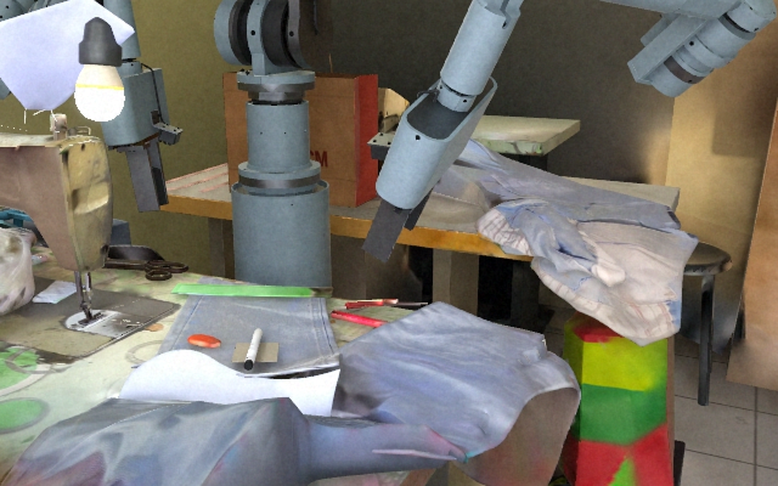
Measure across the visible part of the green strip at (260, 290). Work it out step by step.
Actual size ≈ 21.2 cm
Edge pixels: (173, 288), (331, 293)
Size in the image = √((331 - 173)² + (293 - 288)²) = 158 px
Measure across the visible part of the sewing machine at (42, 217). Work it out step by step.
Actual size ≈ 26.9 cm
Edge pixels: (6, 132), (97, 347)
Size in the image = √((97 - 6)² + (347 - 132)²) = 233 px
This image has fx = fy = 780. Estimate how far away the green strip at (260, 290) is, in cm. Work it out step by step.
Distance = focal length × actual size / size in the image = 780 × 21.2 / 158 = 104.7 cm
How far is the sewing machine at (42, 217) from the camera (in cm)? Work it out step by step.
Distance = focal length × actual size / size in the image = 780 × 26.9 / 233 = 90.1 cm
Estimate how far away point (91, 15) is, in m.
0.785
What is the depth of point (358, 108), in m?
1.522
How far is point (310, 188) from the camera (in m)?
1.268
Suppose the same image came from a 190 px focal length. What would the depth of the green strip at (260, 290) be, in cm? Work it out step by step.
Distance = focal length × actual size / size in the image = 190 × 21.2 / 158 = 25.5 cm
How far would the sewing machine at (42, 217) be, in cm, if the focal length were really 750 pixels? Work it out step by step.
Distance = focal length × actual size / size in the image = 750 × 26.9 / 233 = 86.6 cm
